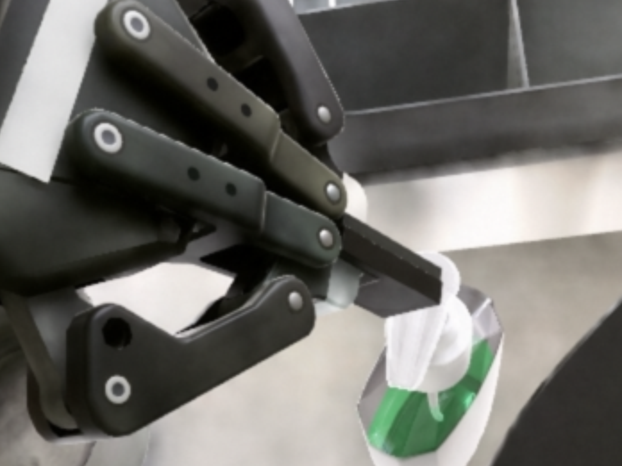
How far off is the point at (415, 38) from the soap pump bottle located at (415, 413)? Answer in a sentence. That's roughly 14.8 cm.
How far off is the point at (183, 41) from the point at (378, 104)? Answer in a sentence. That's roughly 20.0 cm.
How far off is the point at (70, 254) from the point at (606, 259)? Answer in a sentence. That's roughly 32.1 cm.
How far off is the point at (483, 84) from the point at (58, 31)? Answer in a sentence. That's roughly 22.9 cm.
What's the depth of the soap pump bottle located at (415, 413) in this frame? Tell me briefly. Looks like 27.8 cm.
